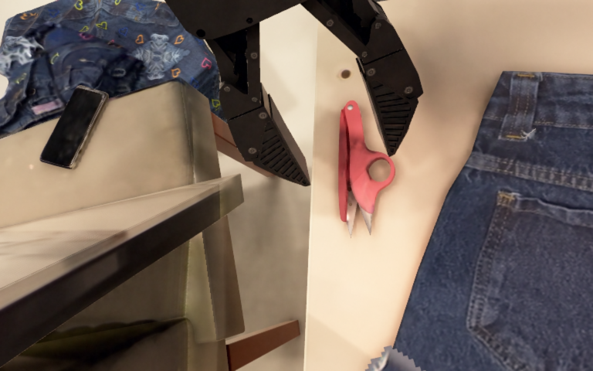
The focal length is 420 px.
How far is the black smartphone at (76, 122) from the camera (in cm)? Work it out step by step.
Real span: about 15.6 cm
Edges: (55, 166), (93, 88)
Apparent span = sqrt((93 - 55)^2 + (166 - 88)^2) = 87 px
Distance = focal length * real span / apparent span = 420 * 15.6 / 87 = 75.3 cm
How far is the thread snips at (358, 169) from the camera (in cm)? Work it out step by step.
Real span: about 4.6 cm
Edges: (338, 169), (395, 169)
Apparent span = 395 - 338 = 57 px
Distance = focal length * real span / apparent span = 420 * 4.6 / 57 = 33.9 cm
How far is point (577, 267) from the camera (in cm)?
28.0
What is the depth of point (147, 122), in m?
0.73
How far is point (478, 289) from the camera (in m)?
0.29
